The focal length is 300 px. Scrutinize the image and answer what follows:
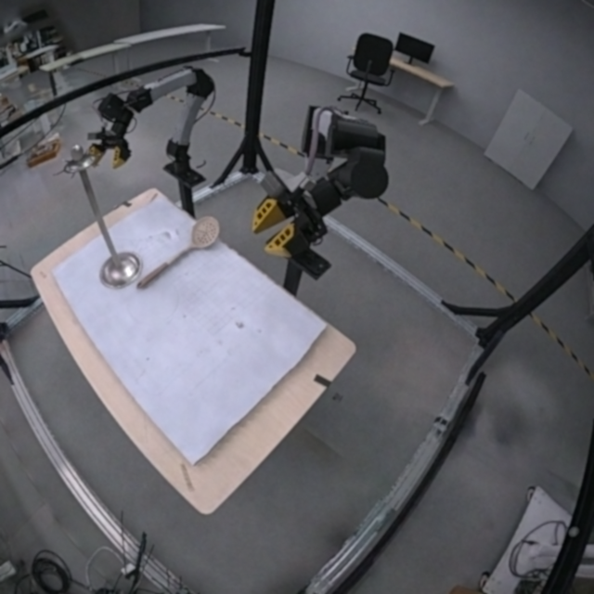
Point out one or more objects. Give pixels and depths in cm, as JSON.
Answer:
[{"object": "brown slotted spoon", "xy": [209, 221], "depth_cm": 93.5}, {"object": "silver metal utensil stand", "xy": [129, 263], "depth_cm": 83.6}]

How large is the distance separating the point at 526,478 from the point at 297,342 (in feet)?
5.57

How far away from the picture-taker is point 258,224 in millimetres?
480

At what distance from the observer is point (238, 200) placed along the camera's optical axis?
6.717 feet

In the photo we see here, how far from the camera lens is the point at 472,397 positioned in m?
1.41

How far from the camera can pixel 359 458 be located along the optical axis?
1.22 metres

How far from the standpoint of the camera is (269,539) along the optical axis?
971 mm

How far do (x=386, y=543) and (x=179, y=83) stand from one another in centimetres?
194.8

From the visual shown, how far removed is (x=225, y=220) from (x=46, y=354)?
1.38 meters

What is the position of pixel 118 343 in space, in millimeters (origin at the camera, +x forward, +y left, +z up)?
(707, 477, -125)

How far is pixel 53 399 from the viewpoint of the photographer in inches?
43.38

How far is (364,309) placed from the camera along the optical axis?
5.530 ft

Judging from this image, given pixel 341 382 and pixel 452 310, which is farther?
pixel 452 310

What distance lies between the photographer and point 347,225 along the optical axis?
206.0cm

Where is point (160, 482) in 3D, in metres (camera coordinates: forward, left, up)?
(1.030, 0.581, -0.786)

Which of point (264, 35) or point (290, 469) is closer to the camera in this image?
point (290, 469)

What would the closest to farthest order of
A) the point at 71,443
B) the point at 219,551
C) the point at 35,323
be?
the point at 219,551
the point at 71,443
the point at 35,323

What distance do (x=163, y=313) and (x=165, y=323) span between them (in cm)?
3.3
